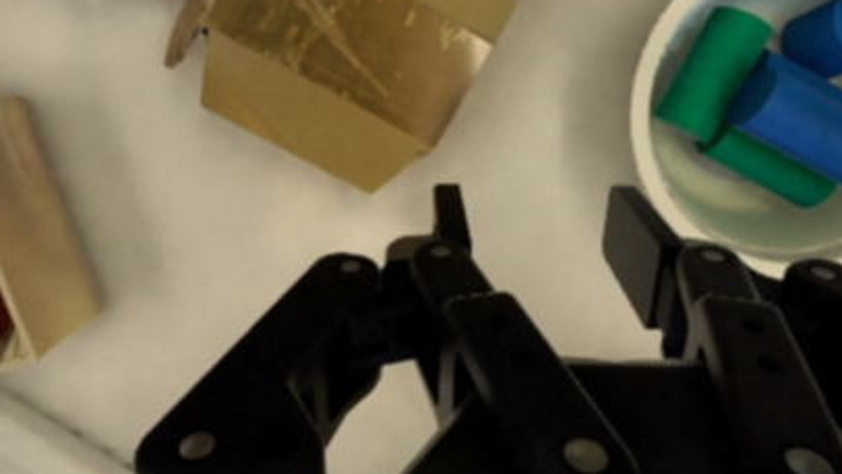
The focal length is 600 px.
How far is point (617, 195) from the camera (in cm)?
15.8
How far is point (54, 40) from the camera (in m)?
0.329
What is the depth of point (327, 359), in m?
0.122
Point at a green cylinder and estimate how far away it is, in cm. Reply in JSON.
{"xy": [700, 81], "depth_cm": 28.3}
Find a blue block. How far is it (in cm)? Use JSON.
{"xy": [832, 34], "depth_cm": 27.6}
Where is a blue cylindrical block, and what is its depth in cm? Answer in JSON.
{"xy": [828, 123], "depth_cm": 25.7}
